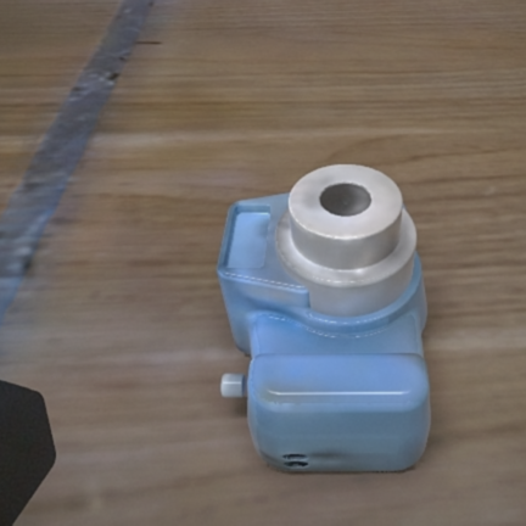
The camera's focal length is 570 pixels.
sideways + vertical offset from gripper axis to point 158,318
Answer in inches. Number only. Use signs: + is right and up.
(-2.1, -1.1)
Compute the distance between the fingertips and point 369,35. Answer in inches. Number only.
10.4
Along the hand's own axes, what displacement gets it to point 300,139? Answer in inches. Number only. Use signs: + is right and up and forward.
(-0.6, 0.5, 6.8)
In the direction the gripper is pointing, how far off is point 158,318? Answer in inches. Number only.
3.5
